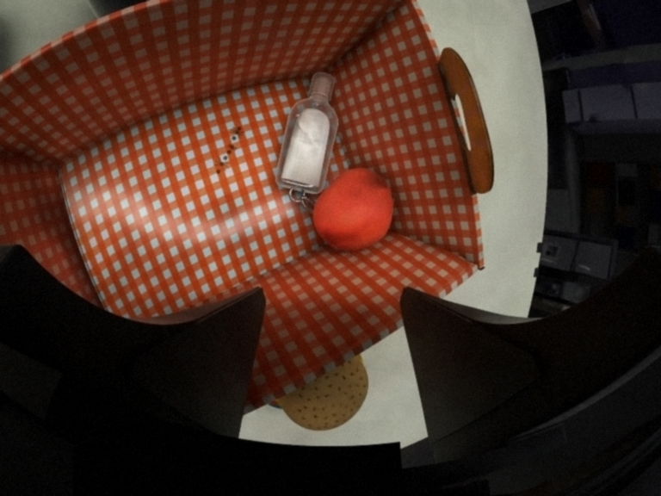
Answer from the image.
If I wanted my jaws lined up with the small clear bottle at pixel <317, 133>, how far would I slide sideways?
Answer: 0.010 meters to the left
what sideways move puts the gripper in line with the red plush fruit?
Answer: 0.005 meters to the right
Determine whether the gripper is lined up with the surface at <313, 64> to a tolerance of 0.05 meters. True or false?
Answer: false
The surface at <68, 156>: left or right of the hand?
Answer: left
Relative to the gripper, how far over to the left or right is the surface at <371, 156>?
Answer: 0.028 meters to the right
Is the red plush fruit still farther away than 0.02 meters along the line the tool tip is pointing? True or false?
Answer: true
